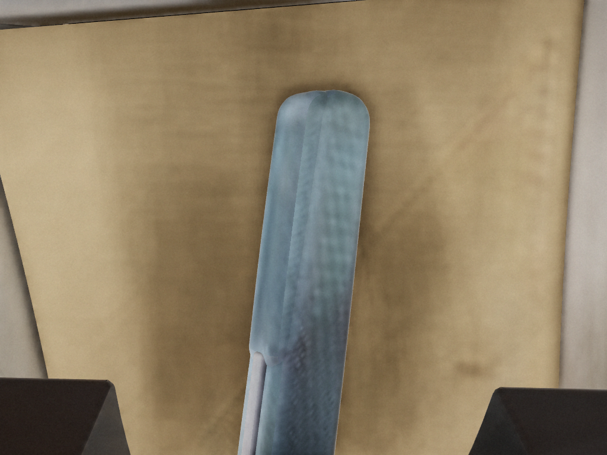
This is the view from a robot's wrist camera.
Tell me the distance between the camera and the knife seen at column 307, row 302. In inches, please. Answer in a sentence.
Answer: It's 5.4 in away.
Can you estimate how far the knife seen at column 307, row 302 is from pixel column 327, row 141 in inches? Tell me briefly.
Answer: Estimated: 1.4 in.
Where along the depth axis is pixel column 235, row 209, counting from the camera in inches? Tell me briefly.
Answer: 6.6 in.
